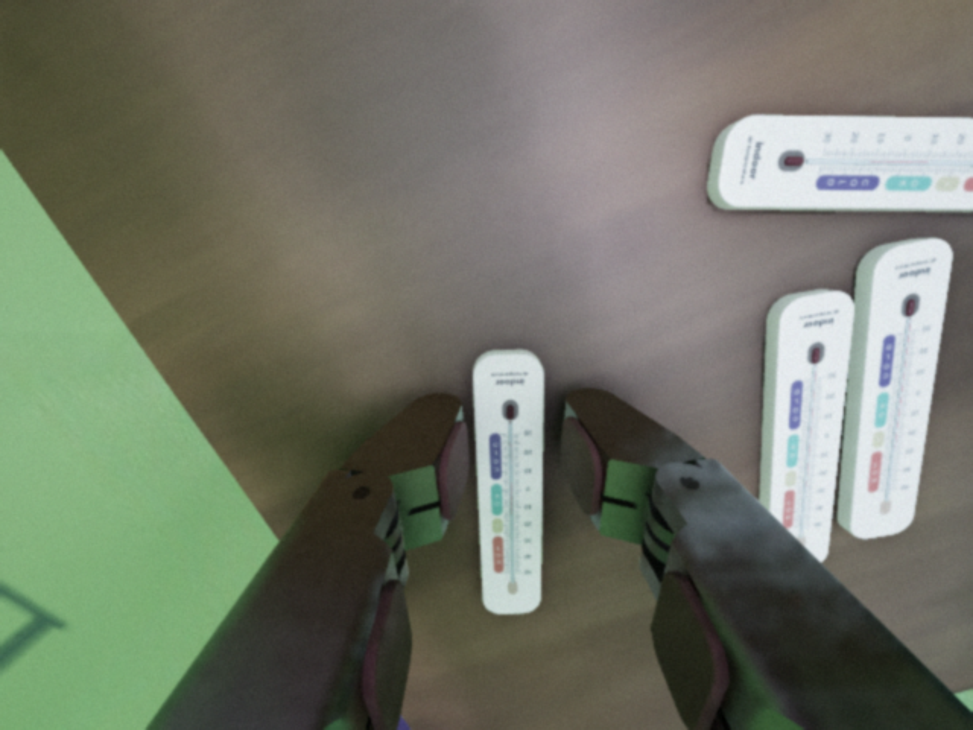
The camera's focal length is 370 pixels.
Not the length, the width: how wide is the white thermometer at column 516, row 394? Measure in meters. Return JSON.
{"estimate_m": 0.031}

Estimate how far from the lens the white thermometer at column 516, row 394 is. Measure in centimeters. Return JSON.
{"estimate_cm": 16.3}

